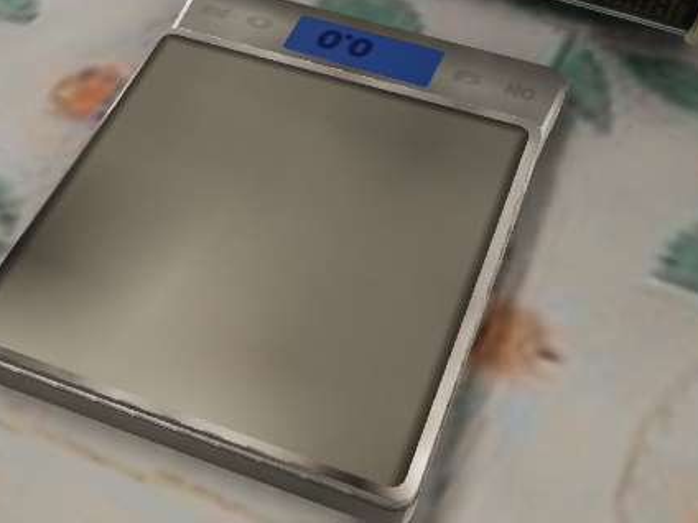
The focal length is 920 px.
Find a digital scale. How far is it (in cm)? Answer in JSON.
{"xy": [338, 334], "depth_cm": 19.2}
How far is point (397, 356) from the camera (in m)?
0.189
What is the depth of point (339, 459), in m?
0.178
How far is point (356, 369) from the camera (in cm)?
18.8
